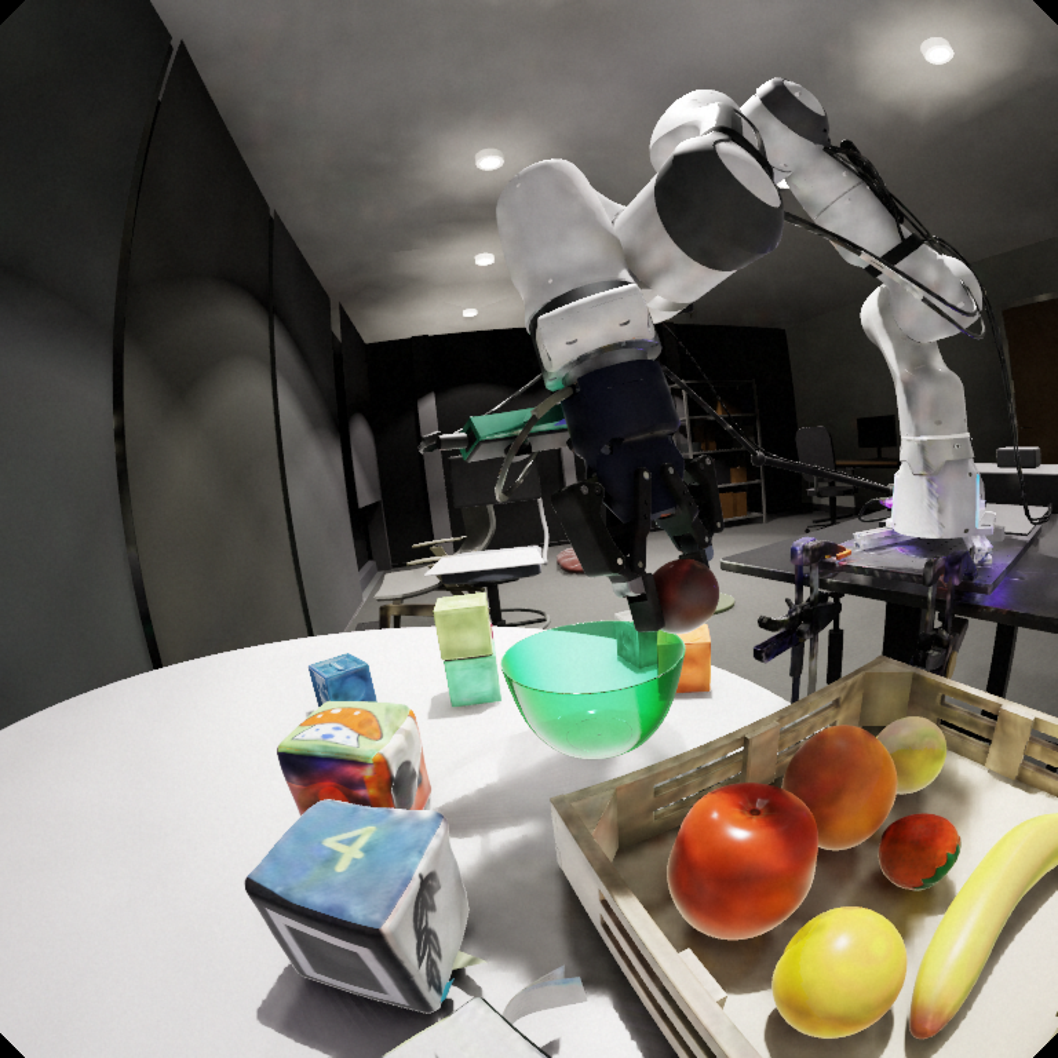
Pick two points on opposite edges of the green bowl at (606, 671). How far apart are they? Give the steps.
Actual size ≈ 12.6 cm
Edges: (509, 690), (676, 690)
Apparent size = 676 − 509 = 167 px
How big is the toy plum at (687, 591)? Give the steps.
Actual size ≈ 4.7 cm
Edges: (682, 559), (693, 630)
Apparent size = √((693 − 682)² + (630 − 559)²) = 72 px
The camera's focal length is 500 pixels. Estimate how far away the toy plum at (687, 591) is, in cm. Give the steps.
Distance from the camera = focal length × actual size ÷ apparent size = 500 × 4.7 ÷ 72 = 32.6 cm
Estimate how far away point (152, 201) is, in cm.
96.1
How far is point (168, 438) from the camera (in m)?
1.20
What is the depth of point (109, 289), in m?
0.87
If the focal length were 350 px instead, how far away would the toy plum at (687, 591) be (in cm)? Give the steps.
Distance from the camera = focal length × actual size ÷ apparent size = 350 × 4.7 ÷ 72 = 22.8 cm
